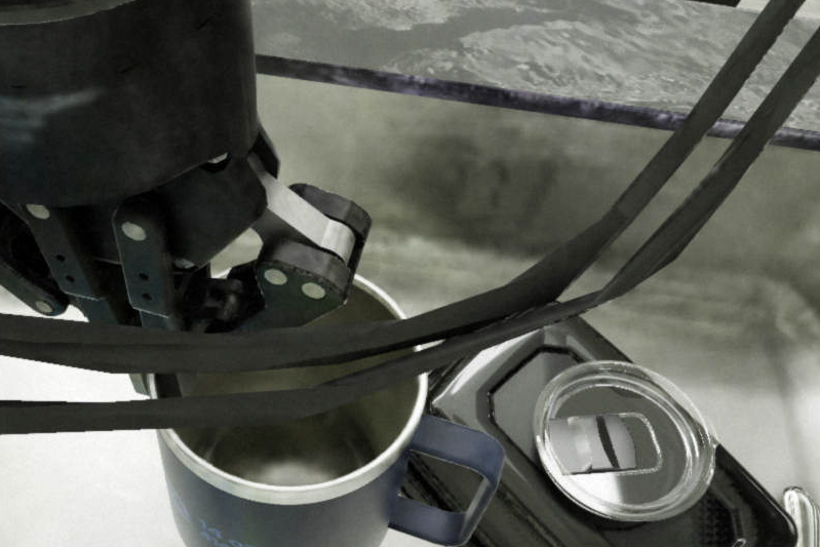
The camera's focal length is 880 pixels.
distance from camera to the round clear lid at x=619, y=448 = 17.4 in
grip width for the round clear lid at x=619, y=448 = 3.5 in
